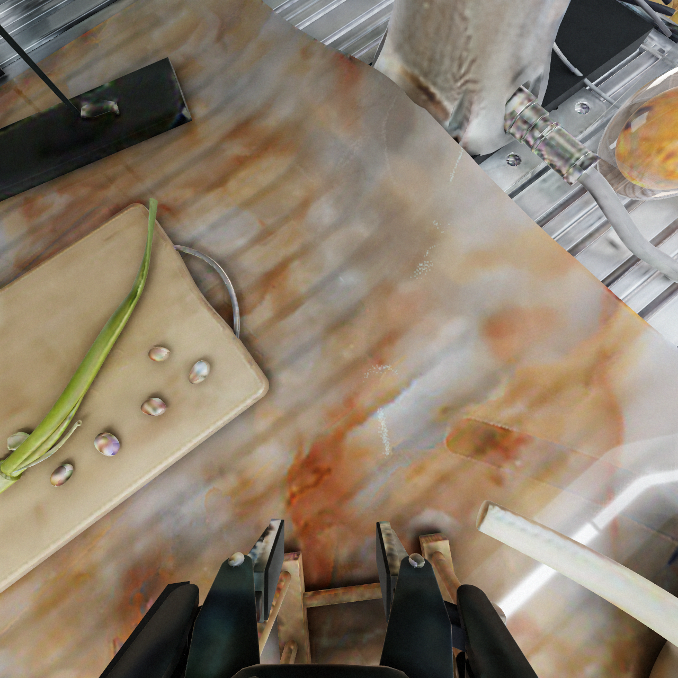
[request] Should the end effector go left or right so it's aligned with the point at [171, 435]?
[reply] Looks like left.
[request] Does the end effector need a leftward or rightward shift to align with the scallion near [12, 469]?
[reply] Left.
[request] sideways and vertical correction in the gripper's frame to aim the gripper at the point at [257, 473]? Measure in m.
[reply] You'd move 0.064 m left and 0.015 m down.
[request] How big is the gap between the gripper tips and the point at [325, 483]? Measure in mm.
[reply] Roughly 107 mm.
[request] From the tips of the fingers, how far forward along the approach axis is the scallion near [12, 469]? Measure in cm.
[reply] About 9.3 cm along the axis.
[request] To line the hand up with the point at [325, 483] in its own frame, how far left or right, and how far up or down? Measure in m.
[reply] You'd move 0.007 m left and 0.022 m down.
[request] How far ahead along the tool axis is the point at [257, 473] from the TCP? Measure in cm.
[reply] Looks like 11.0 cm.
